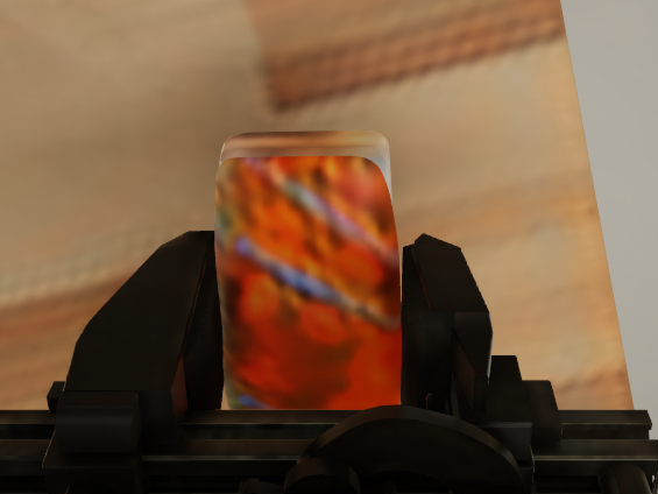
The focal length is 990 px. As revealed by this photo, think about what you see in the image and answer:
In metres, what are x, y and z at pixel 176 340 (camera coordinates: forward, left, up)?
(0.142, 0.022, -0.013)

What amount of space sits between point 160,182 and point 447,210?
0.218 ft

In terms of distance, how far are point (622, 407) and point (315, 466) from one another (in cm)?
16.1

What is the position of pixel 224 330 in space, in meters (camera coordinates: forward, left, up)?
(0.165, 0.017, -0.014)

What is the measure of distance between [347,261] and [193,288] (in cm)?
2.5

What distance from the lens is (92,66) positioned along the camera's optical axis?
21.2 centimetres

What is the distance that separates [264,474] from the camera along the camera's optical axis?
137 mm

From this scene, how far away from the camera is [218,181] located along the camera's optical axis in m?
0.162

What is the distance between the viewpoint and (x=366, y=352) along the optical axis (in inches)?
6.46

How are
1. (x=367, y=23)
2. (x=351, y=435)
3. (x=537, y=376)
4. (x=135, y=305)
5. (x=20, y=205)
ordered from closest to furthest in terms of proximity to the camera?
(x=351, y=435), (x=135, y=305), (x=367, y=23), (x=20, y=205), (x=537, y=376)

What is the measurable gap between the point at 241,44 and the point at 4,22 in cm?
4.9

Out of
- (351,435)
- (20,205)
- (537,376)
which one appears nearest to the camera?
(351,435)

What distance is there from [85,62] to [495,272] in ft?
0.348

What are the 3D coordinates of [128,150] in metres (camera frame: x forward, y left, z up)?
(0.223, 0.045, 0.021)

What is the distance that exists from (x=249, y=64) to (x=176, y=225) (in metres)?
0.044

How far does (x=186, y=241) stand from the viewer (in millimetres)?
169

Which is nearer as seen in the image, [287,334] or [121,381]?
[121,381]

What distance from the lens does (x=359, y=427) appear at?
0.121 meters

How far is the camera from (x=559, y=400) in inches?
10.24

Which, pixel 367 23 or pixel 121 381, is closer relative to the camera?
pixel 121 381

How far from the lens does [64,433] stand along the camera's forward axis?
13.1cm

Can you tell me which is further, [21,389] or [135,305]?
[21,389]

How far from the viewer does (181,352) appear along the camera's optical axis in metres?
0.140
